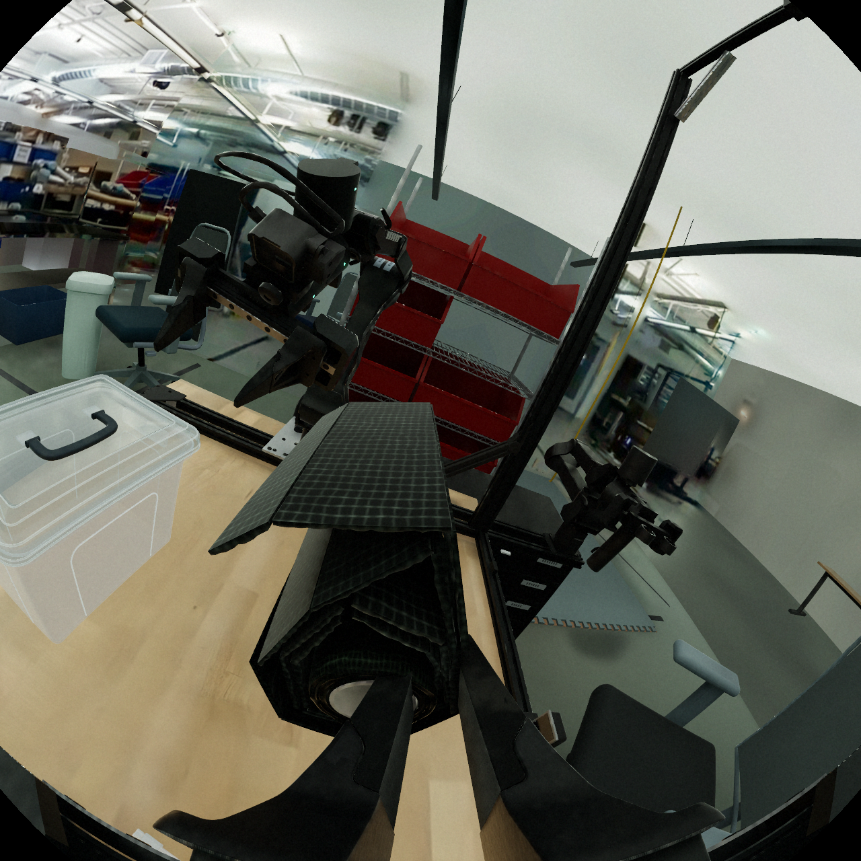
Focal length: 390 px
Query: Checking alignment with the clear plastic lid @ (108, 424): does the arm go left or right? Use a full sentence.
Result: Compared with the jaws, the clear plastic lid @ (108, 424) is off to the left.
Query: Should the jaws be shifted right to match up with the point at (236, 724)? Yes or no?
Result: No
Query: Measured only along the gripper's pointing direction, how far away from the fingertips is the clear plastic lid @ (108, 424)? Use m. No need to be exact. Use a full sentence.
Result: Measured along the approach axis, the fingertips are short of the clear plastic lid @ (108, 424) by 0.19 m.
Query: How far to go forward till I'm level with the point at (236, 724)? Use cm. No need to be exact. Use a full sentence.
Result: Depth-wise, along the approach, the point at (236, 724) lies in front of the fingers by 8 cm.
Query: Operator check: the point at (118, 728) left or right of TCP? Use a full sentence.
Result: Relative to my fingers, the point at (118, 728) is on my left.
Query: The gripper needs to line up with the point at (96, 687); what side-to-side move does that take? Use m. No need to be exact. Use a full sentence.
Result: The left/right displacement of the point at (96, 687) relative to the tool tip is 0.30 m to the left.
